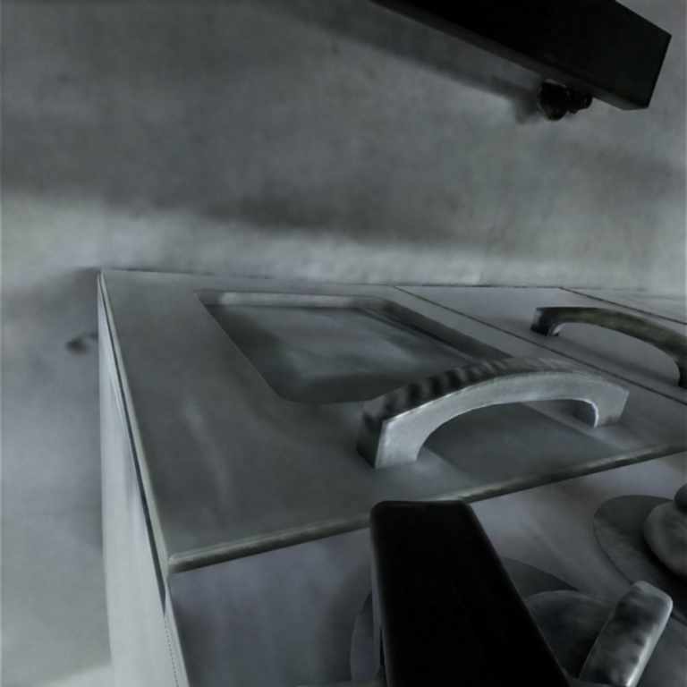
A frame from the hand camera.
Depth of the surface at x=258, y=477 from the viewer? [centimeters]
13.4cm.
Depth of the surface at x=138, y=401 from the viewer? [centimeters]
16.6cm.
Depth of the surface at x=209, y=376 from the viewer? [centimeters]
19.3cm.
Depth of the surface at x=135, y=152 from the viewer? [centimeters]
36.8cm.
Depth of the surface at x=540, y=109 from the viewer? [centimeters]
52.1cm.
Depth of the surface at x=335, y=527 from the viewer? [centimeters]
12.2cm.
